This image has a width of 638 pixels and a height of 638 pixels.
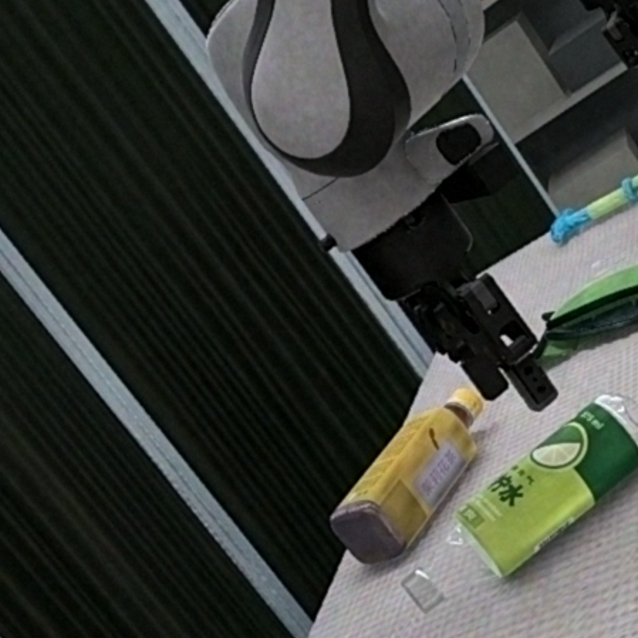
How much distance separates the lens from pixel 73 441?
4.754 ft

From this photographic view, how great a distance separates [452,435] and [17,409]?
21.52 inches

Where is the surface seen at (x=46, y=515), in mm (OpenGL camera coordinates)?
(-299, -214, -1324)

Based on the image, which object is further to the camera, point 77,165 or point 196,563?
point 77,165

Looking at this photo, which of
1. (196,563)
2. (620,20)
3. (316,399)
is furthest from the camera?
(316,399)

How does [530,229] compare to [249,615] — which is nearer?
[249,615]

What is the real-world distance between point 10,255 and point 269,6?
3.108 feet

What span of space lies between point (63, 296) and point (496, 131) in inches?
41.98

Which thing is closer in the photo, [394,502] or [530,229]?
[394,502]

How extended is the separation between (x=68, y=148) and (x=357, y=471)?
24.79 inches

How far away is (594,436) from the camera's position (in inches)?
34.13

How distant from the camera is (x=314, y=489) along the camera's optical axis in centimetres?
176.4

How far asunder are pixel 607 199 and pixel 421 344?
55.3cm

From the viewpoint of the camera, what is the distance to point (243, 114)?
0.83 metres

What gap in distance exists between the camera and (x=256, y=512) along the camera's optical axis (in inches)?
65.95

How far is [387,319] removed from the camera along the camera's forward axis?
2003mm

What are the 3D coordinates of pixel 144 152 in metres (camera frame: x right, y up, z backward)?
(-0.252, 0.239, -1.780)

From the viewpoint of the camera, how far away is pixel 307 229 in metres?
1.96

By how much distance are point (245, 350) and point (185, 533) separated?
32.9 centimetres

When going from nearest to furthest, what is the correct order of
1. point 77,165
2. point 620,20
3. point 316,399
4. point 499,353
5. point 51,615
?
point 499,353, point 51,615, point 620,20, point 77,165, point 316,399

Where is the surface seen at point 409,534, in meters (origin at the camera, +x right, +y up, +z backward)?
(0.078, -0.185, -1.034)

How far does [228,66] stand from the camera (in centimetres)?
80.8

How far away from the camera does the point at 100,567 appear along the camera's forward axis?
135.1 centimetres
